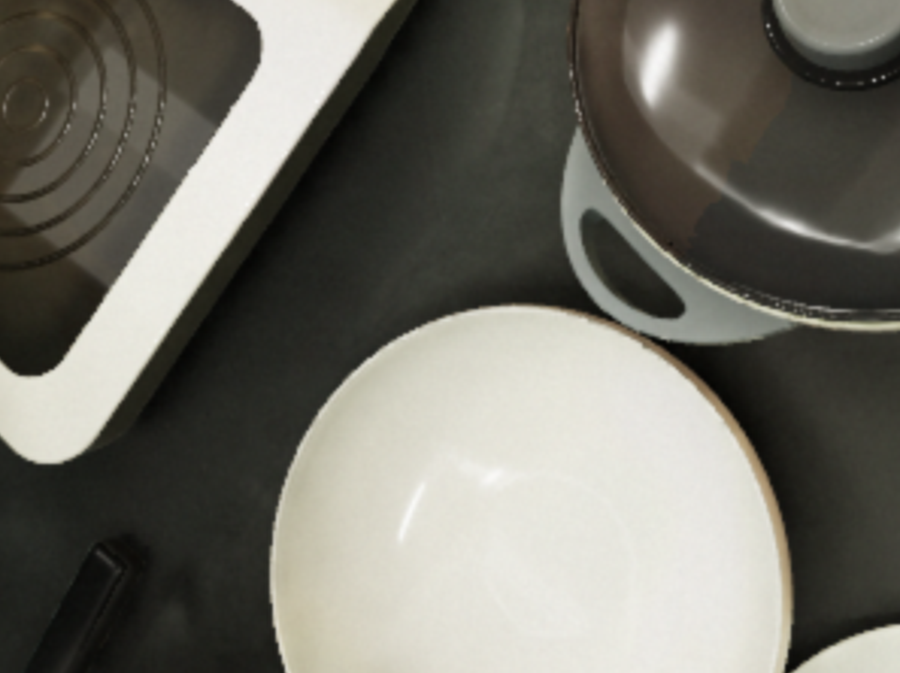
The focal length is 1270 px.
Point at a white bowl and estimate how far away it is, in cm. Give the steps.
Location: (516, 447)
Opposite edges: (272, 536), (784, 536)
Apparent span = 784 - 272 = 512 px
Physical span ≈ 11.7 cm
Depth = focal length · physical span / apparent span = 1270 · 11.7 / 512 = 29.0 cm
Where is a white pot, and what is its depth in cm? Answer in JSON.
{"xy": [710, 304], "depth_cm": 25.6}
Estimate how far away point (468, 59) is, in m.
0.34
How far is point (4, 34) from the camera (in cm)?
35.5
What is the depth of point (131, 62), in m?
0.34
